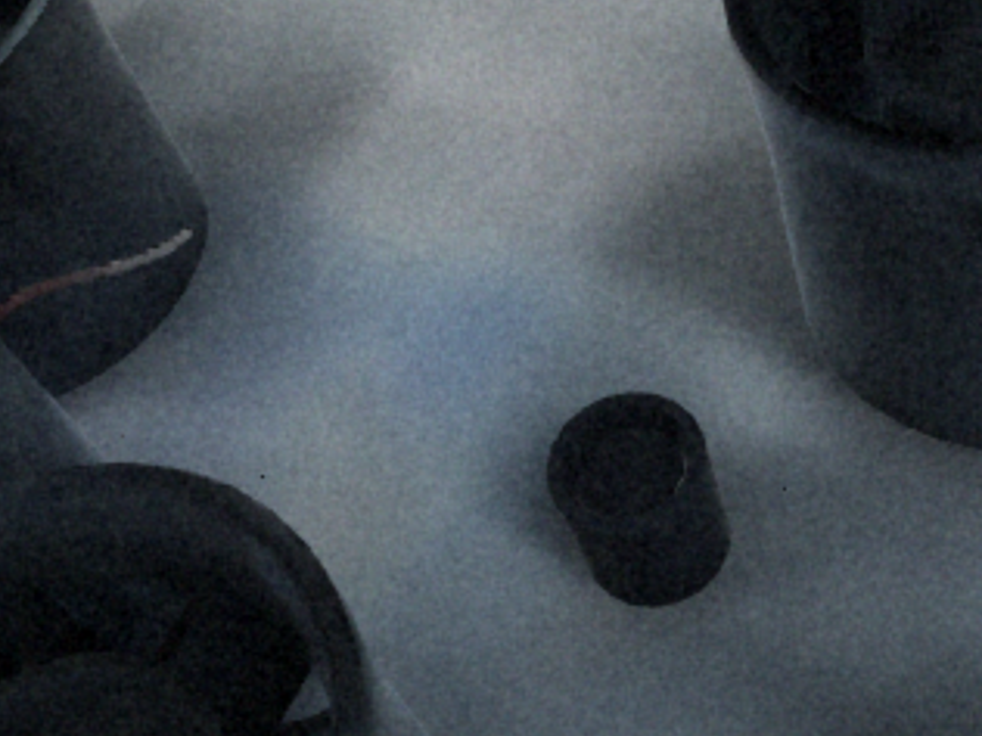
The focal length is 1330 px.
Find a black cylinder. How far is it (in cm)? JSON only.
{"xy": [623, 495], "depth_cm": 13.9}
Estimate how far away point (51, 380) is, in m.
0.183
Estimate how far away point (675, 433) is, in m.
0.140
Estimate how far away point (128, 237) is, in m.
0.181
